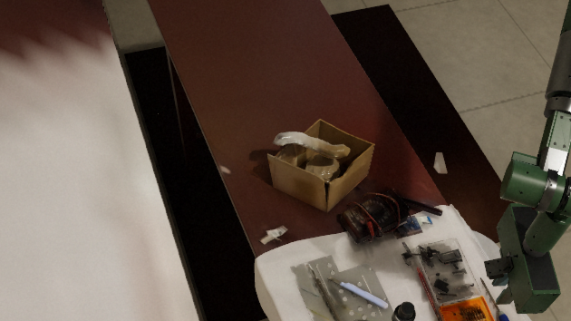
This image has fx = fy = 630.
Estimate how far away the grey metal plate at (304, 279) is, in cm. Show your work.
True size ≈ 14.5 cm
Edge pixels: (307, 310), (378, 280)
Apparent size = √((378 - 307)² + (310 - 280)²) = 77 px
Distance from the camera = focal length × true size / apparent size = 630 × 14.5 / 77 = 118.6 cm
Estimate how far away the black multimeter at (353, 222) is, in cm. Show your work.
True size ≈ 6.9 cm
Edge pixels: (347, 209), (363, 241)
Apparent size = √((363 - 347)² + (241 - 209)²) = 36 px
Distance from the camera = focal length × true size / apparent size = 630 × 6.9 / 36 = 120.8 cm
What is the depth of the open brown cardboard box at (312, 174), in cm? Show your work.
True size ≈ 15.7 cm
Edge pixels: (301, 200), (334, 126)
Apparent size = √((334 - 301)² + (200 - 126)²) = 81 px
Distance from the camera = focal length × true size / apparent size = 630 × 15.7 / 81 = 122.1 cm
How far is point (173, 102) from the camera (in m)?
2.315
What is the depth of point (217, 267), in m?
1.969
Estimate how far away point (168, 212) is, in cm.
197.1
